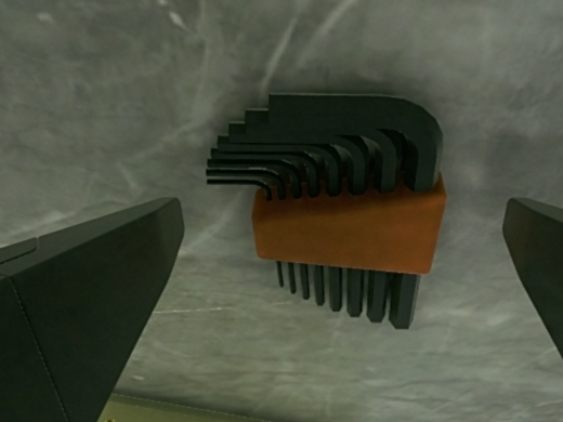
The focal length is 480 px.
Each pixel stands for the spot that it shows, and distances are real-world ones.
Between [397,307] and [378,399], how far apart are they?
9.0 cm

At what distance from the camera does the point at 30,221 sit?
15.0cm

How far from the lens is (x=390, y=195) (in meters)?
0.118

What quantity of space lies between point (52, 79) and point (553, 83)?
0.375 ft

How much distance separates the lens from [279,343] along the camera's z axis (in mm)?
194

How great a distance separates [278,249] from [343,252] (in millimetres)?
18

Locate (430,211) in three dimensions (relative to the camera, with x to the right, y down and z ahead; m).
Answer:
(0.038, 0.000, 0.118)

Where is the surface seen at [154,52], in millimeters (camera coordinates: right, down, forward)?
(-27, -35, 106)

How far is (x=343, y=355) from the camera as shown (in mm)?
198

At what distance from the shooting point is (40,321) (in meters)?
0.075

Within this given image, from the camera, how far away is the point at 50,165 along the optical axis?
133 mm

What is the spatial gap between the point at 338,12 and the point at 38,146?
8.3 cm

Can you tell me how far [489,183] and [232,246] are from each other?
0.078 m

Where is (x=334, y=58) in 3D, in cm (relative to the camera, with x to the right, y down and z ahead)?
(1.2, -3.4, 10.2)

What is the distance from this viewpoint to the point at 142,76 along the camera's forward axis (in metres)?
0.110

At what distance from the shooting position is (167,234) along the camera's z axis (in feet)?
0.365

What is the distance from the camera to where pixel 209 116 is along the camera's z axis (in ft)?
0.383
